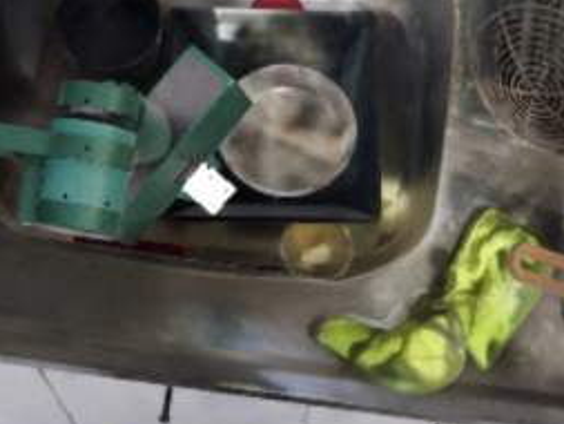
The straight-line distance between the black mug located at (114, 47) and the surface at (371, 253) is 0.3 m.
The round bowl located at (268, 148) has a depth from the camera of 1.4 m.
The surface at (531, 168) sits 1.2 m from the camera.
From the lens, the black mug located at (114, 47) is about 1.4 m away.
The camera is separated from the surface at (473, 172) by 1.2 m.
